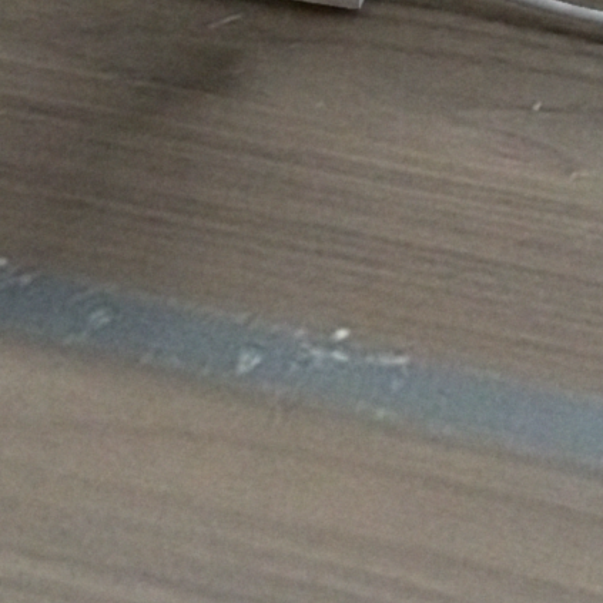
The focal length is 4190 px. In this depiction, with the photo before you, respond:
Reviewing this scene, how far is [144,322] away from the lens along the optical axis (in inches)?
38.10

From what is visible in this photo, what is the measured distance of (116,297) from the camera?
3.195 feet

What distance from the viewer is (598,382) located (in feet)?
3.114

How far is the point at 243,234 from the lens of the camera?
0.986 meters

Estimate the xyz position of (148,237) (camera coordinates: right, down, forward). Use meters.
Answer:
(-0.036, -0.015, 0.987)

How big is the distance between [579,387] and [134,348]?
0.335 ft

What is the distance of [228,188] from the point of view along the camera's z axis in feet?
3.272

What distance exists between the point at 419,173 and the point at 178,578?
0.445ft

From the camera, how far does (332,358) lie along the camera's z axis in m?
0.957

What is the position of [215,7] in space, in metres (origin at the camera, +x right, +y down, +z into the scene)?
(-0.021, -0.073, 1.042)

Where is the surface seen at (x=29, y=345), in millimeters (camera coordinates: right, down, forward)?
(-63, 10, 964)

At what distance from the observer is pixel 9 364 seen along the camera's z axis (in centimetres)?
96.0

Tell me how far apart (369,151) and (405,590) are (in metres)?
0.137

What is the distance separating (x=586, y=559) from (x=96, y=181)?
0.165m

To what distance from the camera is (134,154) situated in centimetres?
100.7

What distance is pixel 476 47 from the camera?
102.8 centimetres
